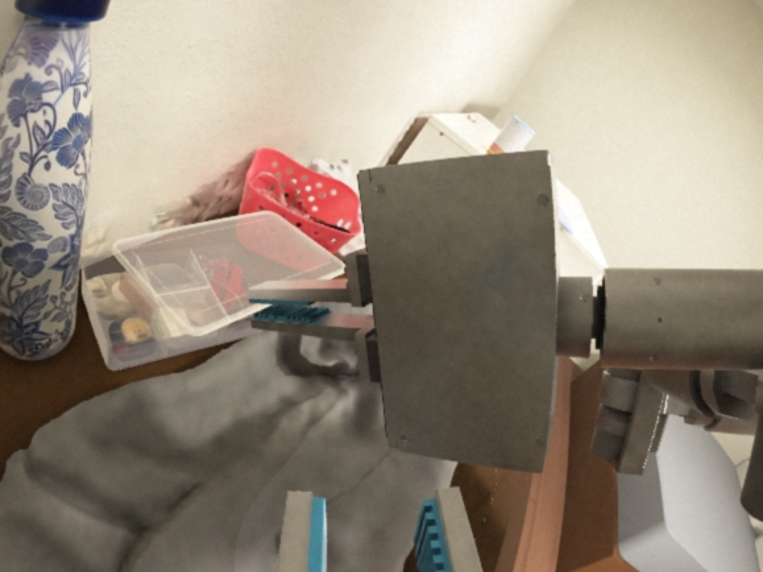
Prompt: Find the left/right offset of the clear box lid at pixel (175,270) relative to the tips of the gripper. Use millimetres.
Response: left by 111 mm

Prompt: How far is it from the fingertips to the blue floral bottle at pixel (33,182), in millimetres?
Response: ~204 mm

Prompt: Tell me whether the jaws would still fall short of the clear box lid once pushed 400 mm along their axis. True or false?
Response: false

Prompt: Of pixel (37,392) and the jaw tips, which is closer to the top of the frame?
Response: pixel (37,392)

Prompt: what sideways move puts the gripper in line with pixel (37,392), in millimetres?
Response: left by 228 mm

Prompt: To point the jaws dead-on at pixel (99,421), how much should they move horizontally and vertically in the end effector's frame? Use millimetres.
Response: left by 168 mm, then down by 86 mm

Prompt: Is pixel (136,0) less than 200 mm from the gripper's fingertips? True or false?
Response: false

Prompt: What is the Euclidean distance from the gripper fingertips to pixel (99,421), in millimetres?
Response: ~220 mm

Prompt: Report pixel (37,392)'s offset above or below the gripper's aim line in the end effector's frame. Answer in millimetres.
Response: down by 77 mm

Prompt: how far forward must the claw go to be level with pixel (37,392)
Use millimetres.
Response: ~124 mm

